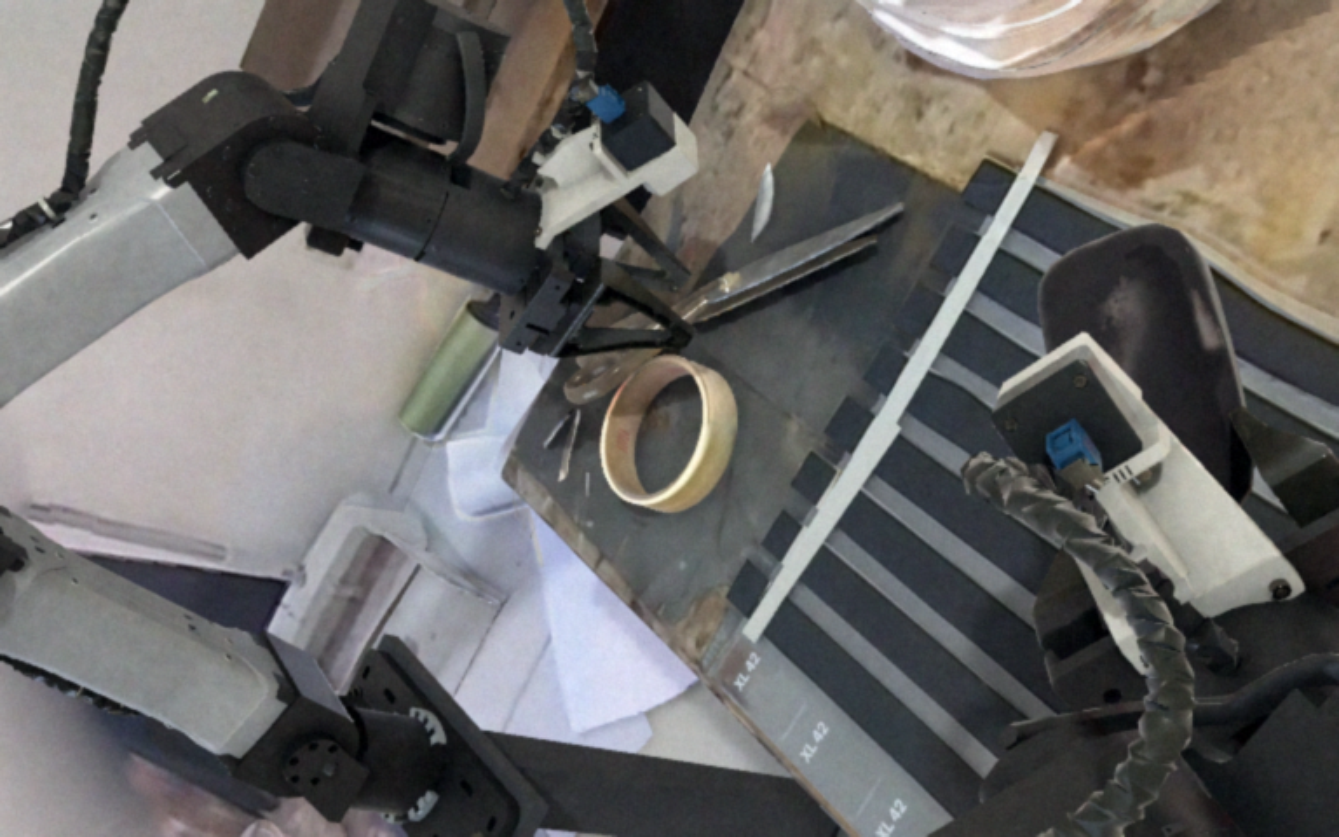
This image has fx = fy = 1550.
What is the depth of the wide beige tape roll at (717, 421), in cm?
90.2
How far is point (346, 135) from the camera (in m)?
0.75
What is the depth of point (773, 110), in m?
0.95
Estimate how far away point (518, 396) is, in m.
1.75
